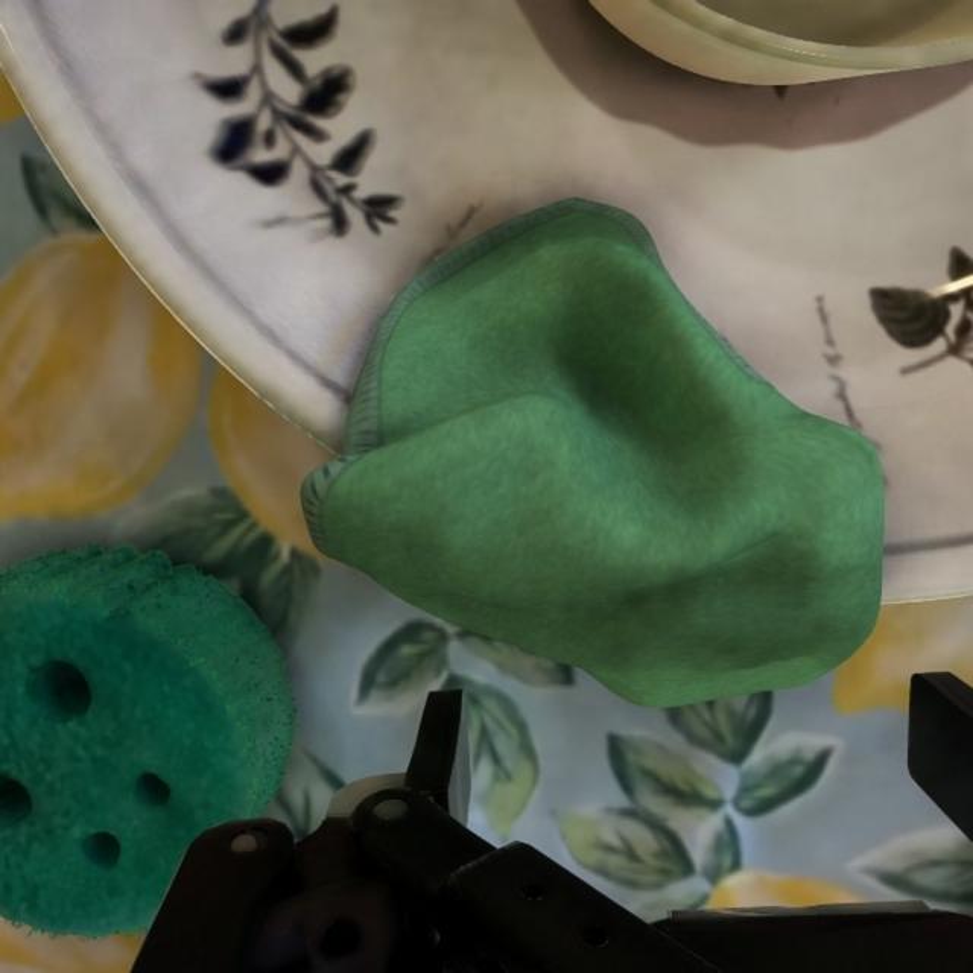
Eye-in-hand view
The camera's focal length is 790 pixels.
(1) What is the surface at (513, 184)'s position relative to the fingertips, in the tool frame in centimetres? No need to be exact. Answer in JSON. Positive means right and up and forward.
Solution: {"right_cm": -3, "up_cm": 11, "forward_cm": 5}
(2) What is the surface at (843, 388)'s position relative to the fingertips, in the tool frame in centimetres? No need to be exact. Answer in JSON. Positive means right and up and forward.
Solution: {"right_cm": 4, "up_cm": 6, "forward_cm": 3}
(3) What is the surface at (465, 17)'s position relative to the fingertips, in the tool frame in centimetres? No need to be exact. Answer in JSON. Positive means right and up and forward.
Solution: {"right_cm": -4, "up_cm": 15, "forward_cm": 5}
